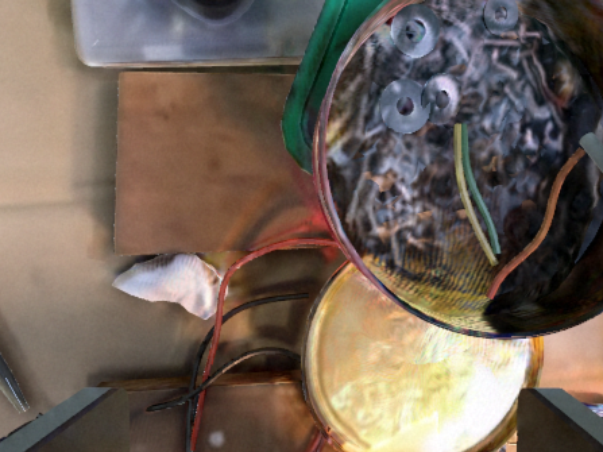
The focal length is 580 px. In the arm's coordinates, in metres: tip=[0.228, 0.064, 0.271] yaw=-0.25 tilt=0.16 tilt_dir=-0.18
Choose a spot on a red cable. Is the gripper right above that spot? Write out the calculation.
Red cable: at (219, 302)
Where the gripper would land: (269, 296)
Error right in the image: about -0.029 m
Error up in the image: about 0.000 m
Image right, in the arm's axes = (cos(yaw), sin(yaw)) = (cos(-0.25), sin(-0.25)) = (0.969, -0.247)
Image up, in the arm's axes = (-sin(yaw), cos(yaw)) = (0.247, 0.969)
Move = error right * image right + error up * image up = -0.029 * (0.969, -0.247) + 0.000 * (0.247, 0.969) = (-0.028, 0.007) m
Goal = tip + move = (0.228, 0.064) + (-0.028, 0.007) = (0.200, 0.071) m
Distance to move = sqrt((-0.028)^2 + 0.007^2) = 0.029 m
Lined up (within 0.02 m)? 0.029 >= 0.02, so no
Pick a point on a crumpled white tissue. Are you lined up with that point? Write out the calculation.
Crumpled white tissue: at (194, 293)
Where the gripper would land: (269, 296)
Error right in the image: about -0.042 m
Error up in the image: about 0.005 m
Image right, in the arm's axes = (cos(yaw), sin(yaw)) = (cos(-0.25), sin(-0.25)) = (0.969, -0.247)
Image up, in the arm's axes = (-sin(yaw), cos(yaw)) = (0.247, 0.969)
Move = error right * image right + error up * image up = -0.042 * (0.969, -0.247) + 0.005 * (0.247, 0.969) = (-0.039, 0.015) m
Goal = tip + move = (0.228, 0.064) + (-0.039, 0.015) = (0.189, 0.079) m
Distance to move = sqrt((-0.039)^2 + 0.015^2) = 0.042 m
Lined up (within 0.02 m)? 0.042 >= 0.02, so no
